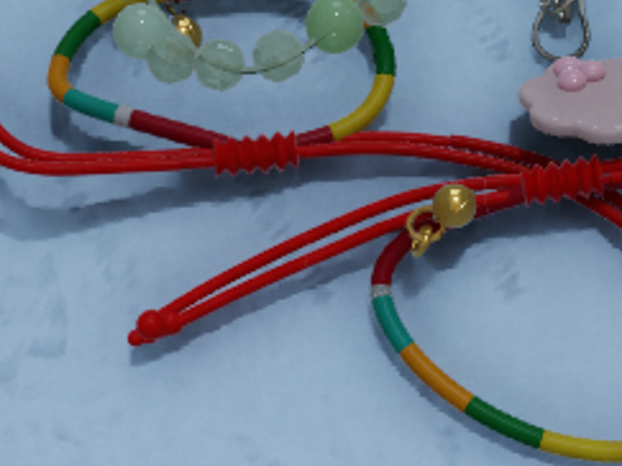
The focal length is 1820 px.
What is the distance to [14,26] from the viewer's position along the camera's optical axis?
0.279 meters

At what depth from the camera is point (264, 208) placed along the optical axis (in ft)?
0.872

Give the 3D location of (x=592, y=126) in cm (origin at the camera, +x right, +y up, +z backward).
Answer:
(3.8, 1.4, -24.8)

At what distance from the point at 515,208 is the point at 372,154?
0.022m

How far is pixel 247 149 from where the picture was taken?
25.9 centimetres

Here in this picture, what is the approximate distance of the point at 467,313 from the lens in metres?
0.258

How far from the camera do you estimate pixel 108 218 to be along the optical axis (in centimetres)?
26.8

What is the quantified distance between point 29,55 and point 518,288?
82mm

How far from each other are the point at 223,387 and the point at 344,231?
2.9 cm

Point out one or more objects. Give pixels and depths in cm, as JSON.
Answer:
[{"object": "red rainbow string bracelet", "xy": [226, 147], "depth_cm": 26.0}]

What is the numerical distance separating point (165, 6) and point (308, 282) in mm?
49

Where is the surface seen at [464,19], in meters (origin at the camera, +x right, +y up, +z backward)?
(0.023, 0.032, -0.271)

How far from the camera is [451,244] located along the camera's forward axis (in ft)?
0.857

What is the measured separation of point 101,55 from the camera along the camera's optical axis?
0.905 feet

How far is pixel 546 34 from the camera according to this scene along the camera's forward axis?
0.269 meters
